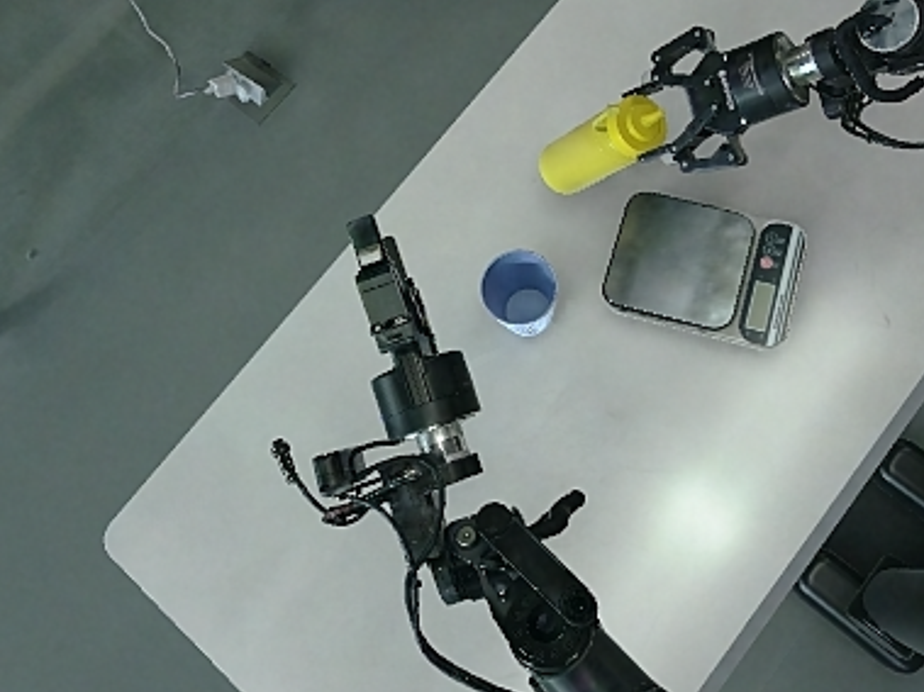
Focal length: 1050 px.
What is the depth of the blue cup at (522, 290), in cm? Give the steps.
Real span ≈ 8.7 cm
Edge pixels: (485, 272), (555, 307)
Span in pixels = sqrt((555 - 485)^2 + (307 - 272)^2) = 78 px
Distance from the camera = focal length * real span / span in pixels = 1050 * 8.7 / 78 = 117.1 cm
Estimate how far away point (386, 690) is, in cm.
108.2
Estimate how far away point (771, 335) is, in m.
1.116
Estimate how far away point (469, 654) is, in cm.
108.2
